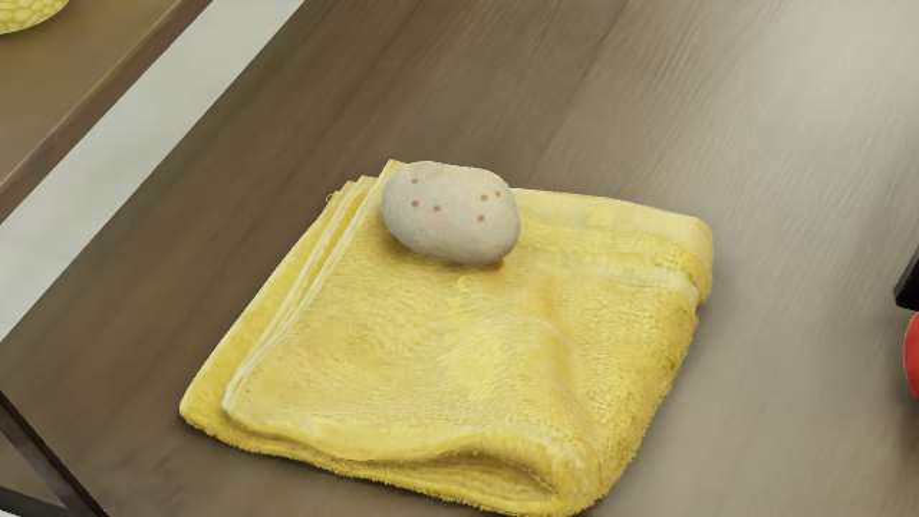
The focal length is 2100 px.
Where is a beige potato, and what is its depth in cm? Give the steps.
Position in the image: (414, 194)
Edge pixels: (380, 202), (520, 223)
Span in pixels = √((520 − 380)² + (223 − 202)²) = 142 px
True span ≈ 6.1 cm
Depth = focal length × true span / span in pixels = 2100 × 6.1 / 142 = 90.2 cm
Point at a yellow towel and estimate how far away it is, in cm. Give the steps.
Position in the image: (389, 322)
Edge pixels: (265, 283), (672, 384)
Span in pixels = √((672 − 265)² + (384 − 283)²) = 419 px
True span ≈ 18.0 cm
Depth = focal length × true span / span in pixels = 2100 × 18.0 / 419 = 90.2 cm
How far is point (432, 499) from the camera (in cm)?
81.2
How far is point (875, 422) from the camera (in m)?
0.839
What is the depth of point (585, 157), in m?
0.975
